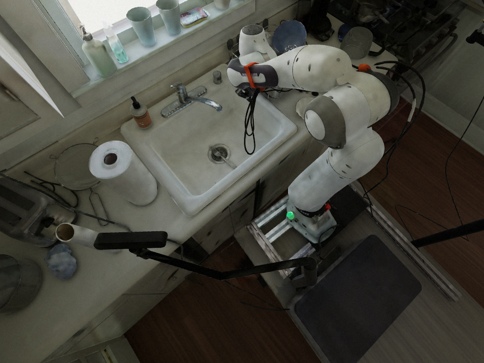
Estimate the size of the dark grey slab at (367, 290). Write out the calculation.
Actual size ≈ 41.4 cm
Edge pixels: (311, 343), (400, 260)
Apparent size = √((400 − 311)² + (343 − 260)²) = 122 px
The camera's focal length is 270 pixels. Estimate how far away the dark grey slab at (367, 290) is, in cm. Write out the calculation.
Distance from the camera = focal length × actual size / apparent size = 270 × 41.4 / 122 = 91.6 cm
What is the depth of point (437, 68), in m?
2.15
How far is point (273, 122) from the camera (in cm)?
129.4
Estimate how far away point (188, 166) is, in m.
1.34
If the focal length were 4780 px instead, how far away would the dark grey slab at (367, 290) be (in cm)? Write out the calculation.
Distance from the camera = focal length × actual size / apparent size = 4780 × 41.4 / 122 = 1622.1 cm
